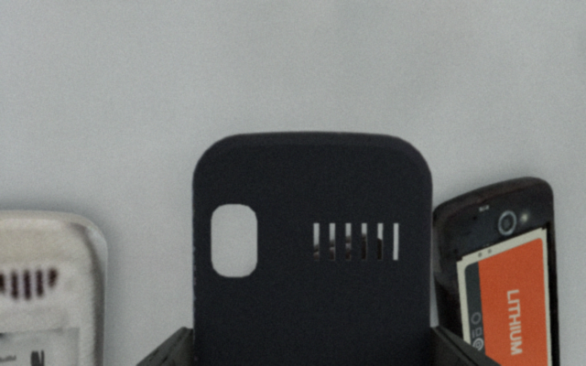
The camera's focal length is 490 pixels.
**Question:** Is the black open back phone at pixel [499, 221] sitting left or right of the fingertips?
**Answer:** Right.

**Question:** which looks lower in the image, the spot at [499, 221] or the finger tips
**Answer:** The finger tips.

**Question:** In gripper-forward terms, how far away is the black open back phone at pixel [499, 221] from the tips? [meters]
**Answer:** 0.093 meters.

